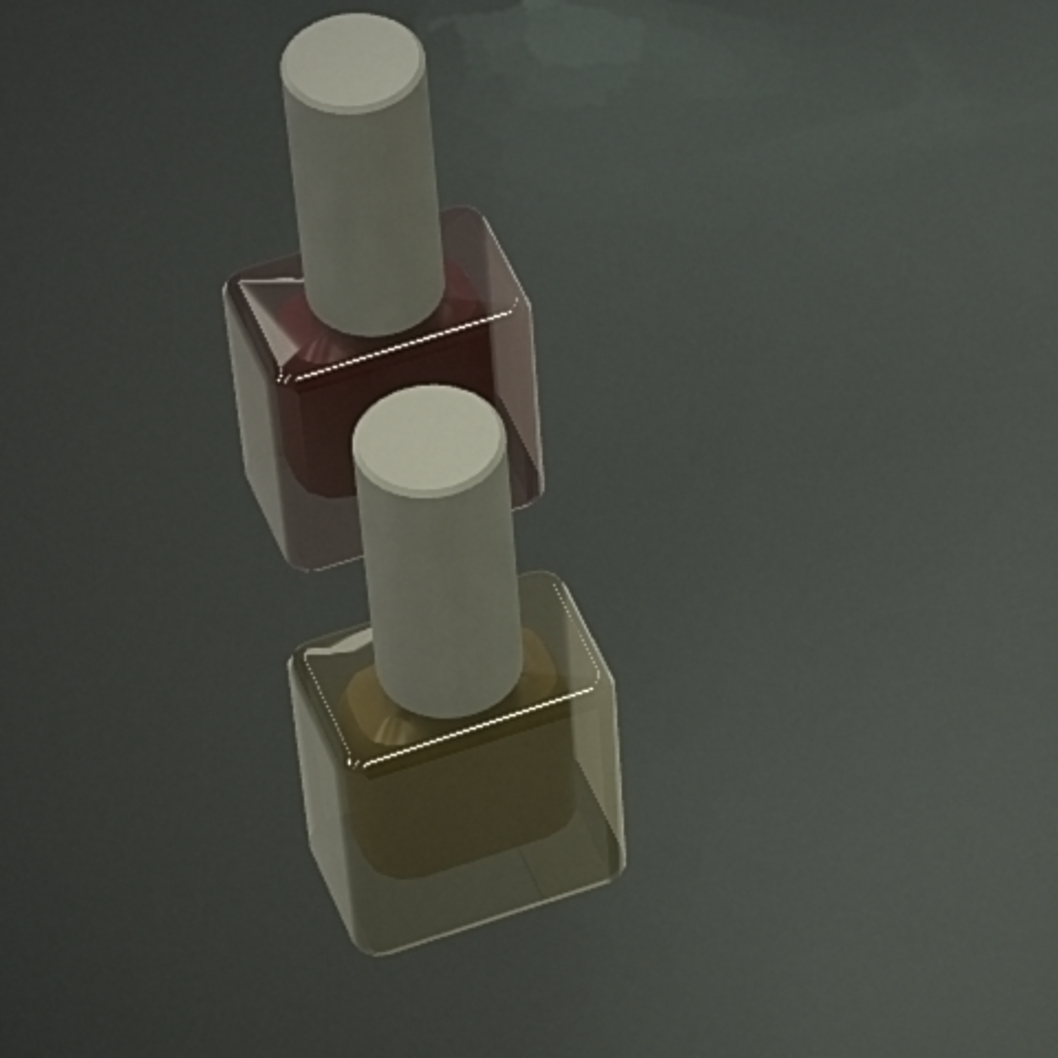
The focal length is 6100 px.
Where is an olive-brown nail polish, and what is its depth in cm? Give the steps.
Location: (448, 816)
Edges: (291, 684), (596, 646)
Size in the image = √((596 - 291)² + (684 - 646)²) = 307 px
Physical size ≈ 3.2 cm
Distance from the camera = focal length · physical size / size in the image = 6100 · 3.2 / 307 = 63.6 cm
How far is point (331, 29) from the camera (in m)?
0.651
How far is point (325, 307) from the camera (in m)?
0.667
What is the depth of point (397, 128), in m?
0.647
